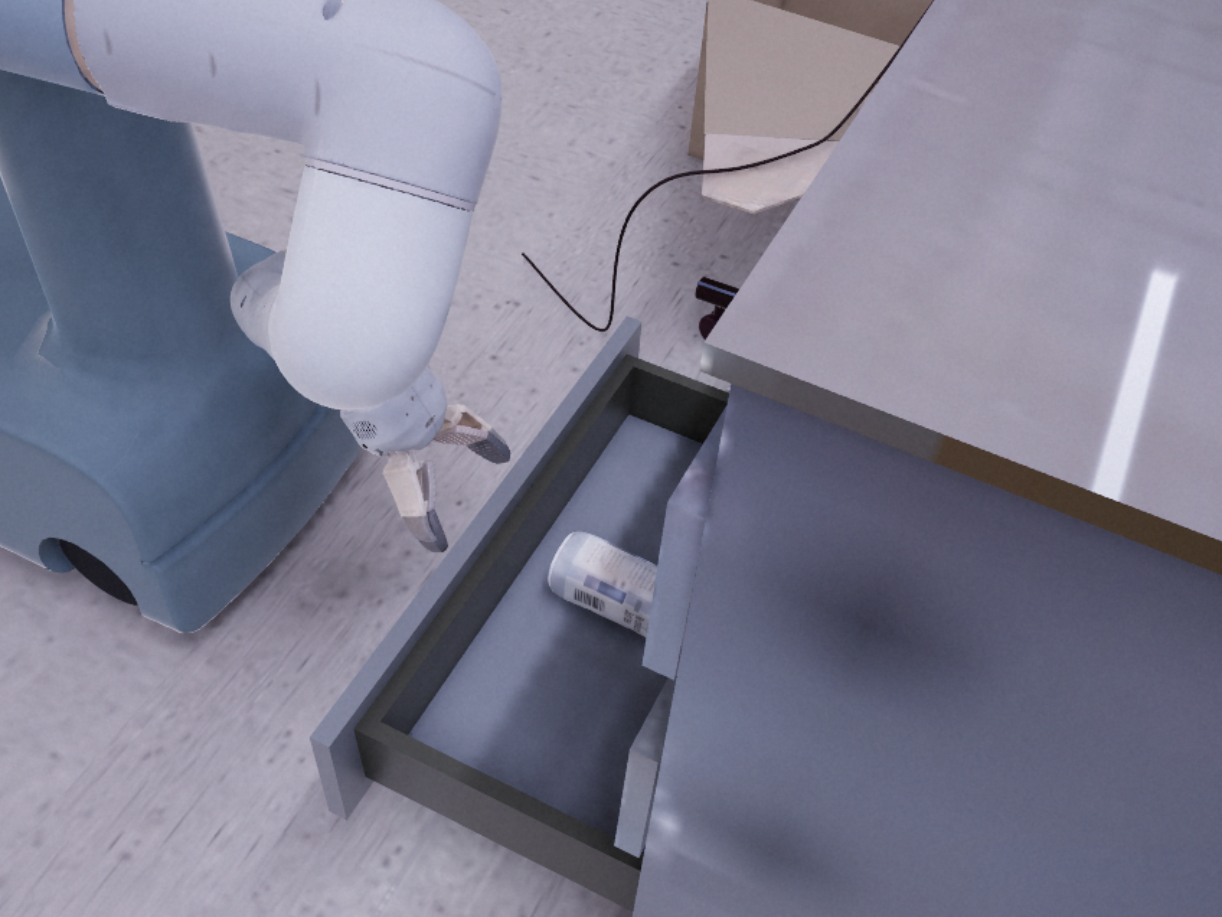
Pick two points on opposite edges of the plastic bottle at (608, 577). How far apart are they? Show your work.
Physical size ≈ 6.8 cm
Edges: (593, 611), (622, 548)
Size in pixels = √((622 - 593)² + (611 - 548)²) = 69 px
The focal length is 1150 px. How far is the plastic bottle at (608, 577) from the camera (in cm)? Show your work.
Distance = focal length × physical size / size in pixels = 1150 × 6.8 / 69 = 113.3 cm
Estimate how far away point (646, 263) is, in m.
1.78
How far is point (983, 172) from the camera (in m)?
0.51
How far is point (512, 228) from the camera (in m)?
1.81
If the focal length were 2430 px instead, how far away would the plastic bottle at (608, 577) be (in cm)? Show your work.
Distance = focal length × physical size / size in pixels = 2430 × 6.8 / 69 = 239.5 cm
